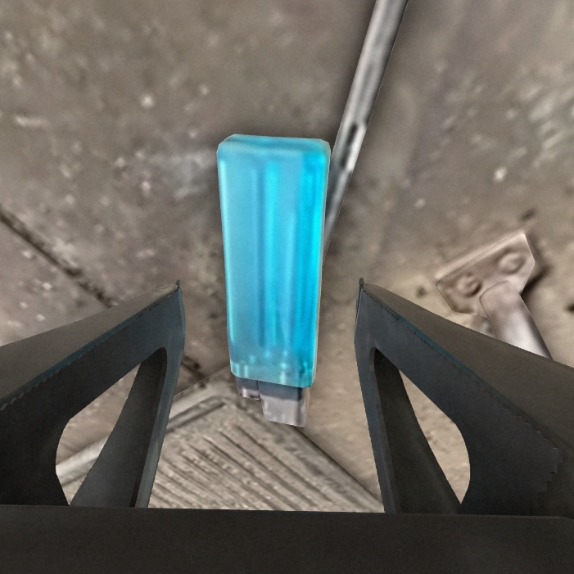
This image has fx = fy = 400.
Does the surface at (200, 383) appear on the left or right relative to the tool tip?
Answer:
left
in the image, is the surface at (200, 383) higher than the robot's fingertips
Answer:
no
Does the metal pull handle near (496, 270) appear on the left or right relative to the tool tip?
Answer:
right
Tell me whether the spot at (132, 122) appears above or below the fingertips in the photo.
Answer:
above
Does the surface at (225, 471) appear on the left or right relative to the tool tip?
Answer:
left
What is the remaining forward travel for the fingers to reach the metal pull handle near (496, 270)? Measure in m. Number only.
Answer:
0.007
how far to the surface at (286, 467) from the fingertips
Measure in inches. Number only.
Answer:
3.4
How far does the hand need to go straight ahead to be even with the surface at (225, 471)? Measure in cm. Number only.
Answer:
1.4
